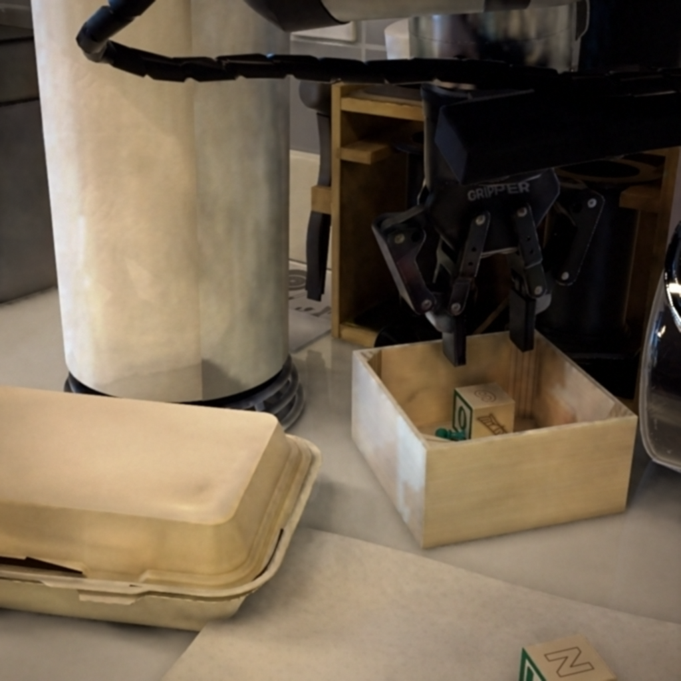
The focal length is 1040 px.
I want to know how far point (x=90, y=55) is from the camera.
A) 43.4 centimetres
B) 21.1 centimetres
A

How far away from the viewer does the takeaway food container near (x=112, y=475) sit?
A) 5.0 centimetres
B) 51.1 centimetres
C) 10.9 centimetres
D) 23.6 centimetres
B

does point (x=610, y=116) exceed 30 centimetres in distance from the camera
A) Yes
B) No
A

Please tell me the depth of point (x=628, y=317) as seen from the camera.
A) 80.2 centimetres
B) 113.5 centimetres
A

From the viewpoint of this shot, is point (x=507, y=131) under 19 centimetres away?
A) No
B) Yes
A

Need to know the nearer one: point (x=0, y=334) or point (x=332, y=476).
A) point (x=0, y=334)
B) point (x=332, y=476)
B

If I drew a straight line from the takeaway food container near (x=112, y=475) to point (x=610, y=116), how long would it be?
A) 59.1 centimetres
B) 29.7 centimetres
B

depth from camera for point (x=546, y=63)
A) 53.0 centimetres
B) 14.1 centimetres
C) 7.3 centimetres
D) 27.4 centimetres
A

